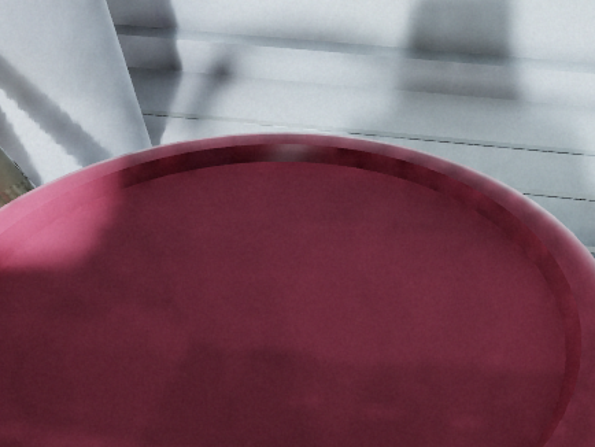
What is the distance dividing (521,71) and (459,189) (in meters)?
0.252

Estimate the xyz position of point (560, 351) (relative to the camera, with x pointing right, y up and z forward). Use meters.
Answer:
(0.021, -0.010, 0.069)

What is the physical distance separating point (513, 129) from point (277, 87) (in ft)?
0.296

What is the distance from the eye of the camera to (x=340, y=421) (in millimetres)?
64

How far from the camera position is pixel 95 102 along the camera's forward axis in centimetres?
26.8

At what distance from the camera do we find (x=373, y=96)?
0.337 metres

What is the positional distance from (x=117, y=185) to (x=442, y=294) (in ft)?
0.114

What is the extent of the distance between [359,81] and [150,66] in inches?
3.23

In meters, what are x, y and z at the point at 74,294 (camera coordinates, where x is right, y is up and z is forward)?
(-0.018, -0.006, 0.078)

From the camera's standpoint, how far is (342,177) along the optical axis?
91 mm

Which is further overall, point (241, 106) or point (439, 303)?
point (241, 106)

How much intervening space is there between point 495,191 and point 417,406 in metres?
0.028

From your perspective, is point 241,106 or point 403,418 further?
point 241,106

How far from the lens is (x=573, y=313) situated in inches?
2.80

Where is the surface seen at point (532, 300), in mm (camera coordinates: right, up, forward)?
(20, -6, 74)

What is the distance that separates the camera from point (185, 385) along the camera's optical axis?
68 millimetres

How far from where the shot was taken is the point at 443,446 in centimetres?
6.2

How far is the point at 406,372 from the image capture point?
0.068m

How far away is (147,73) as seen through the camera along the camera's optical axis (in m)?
0.357

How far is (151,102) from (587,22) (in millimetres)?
159
